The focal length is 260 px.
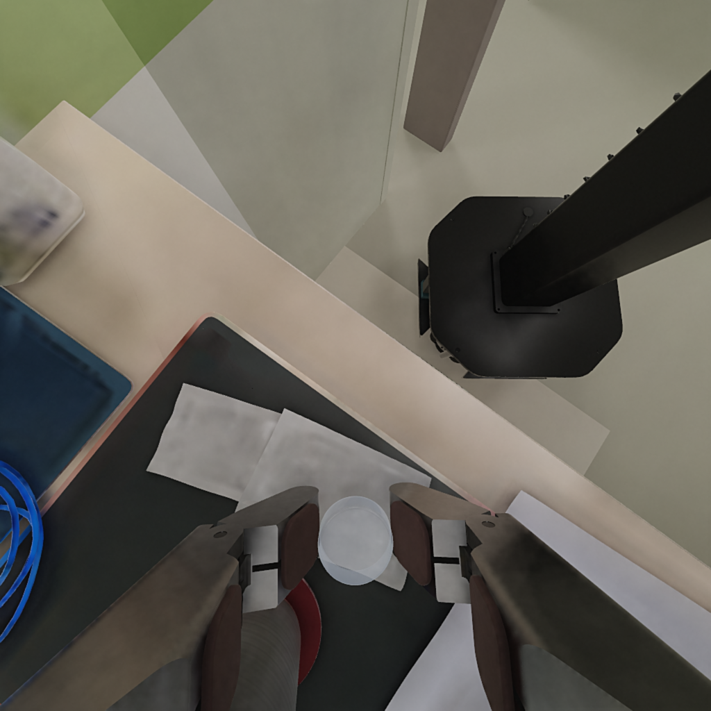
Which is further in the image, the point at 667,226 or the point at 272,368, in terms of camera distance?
the point at 667,226

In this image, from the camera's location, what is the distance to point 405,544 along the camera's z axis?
0.130 metres

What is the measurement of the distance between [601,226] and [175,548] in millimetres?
627

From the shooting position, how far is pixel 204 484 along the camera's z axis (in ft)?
0.628

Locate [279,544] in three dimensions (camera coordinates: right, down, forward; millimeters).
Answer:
(-34, 83, 116)

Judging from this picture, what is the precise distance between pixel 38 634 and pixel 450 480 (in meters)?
0.307

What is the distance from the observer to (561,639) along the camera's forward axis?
5.8 centimetres

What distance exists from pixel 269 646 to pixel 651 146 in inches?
25.70

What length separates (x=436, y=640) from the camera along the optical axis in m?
0.176

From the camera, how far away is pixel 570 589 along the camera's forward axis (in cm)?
7.2

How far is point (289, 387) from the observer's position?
0.664ft

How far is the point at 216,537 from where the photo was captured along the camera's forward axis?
0.105m

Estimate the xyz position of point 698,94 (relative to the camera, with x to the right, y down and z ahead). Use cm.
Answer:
(39.5, -30.0, 30.2)

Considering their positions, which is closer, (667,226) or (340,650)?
(340,650)

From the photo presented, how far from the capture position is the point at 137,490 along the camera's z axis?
193 millimetres

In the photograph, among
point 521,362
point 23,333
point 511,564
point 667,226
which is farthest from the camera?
point 521,362
